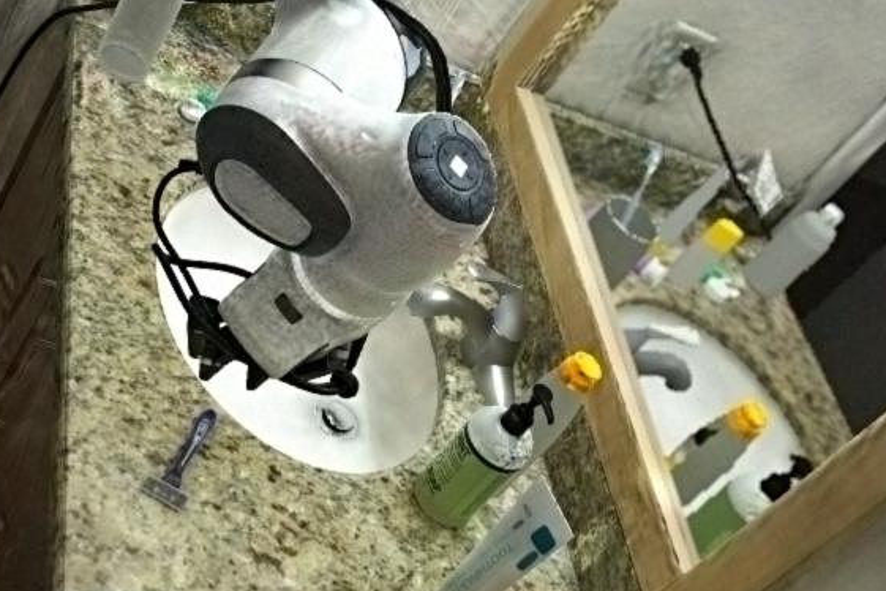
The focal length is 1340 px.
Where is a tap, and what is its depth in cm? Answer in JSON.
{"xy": [496, 342], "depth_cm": 148.5}
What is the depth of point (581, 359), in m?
1.28
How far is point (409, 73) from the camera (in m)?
0.86
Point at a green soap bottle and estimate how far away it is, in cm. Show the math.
Position in the image: (460, 474)
Edge pixels: (447, 442), (499, 491)
Size in the image = √((499 - 447)² + (491 - 442)²) = 71 px
True size ≈ 6.8 cm
Distance = focal length × true size / size in the image = 1340 × 6.8 / 71 = 128.3 cm
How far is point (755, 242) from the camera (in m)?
1.28
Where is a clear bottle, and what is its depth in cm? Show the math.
Position in the image: (139, 11)
Edge pixels: (115, 10), (166, 36)
Size in the image = √((166 - 115)² + (36 - 10)²) = 57 px
True size ≈ 6.3 cm
Distance = focal length × true size / size in the image = 1340 × 6.3 / 57 = 148.1 cm
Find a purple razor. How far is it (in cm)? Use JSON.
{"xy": [168, 484], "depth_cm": 118.1}
